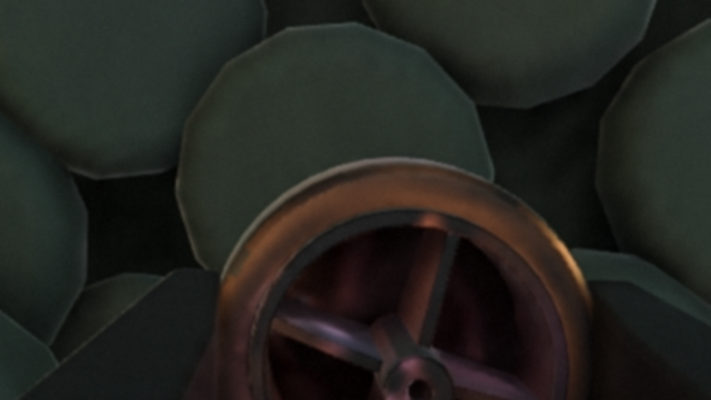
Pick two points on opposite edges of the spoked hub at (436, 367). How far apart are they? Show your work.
Physical size ≈ 2.6 cm
Edge pixels: (247, 367), (568, 367)
Apparent size = 568 - 247 = 321 px
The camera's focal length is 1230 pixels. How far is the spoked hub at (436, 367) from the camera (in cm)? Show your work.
Depth = focal length * physical size / apparent size = 1230 * 2.6 / 321 = 10.0 cm
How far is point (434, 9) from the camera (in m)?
0.18
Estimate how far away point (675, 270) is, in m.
0.17
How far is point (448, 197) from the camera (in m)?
0.10
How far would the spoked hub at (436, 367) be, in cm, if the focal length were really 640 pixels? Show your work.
Depth = focal length * physical size / apparent size = 640 * 2.6 / 321 = 5.2 cm
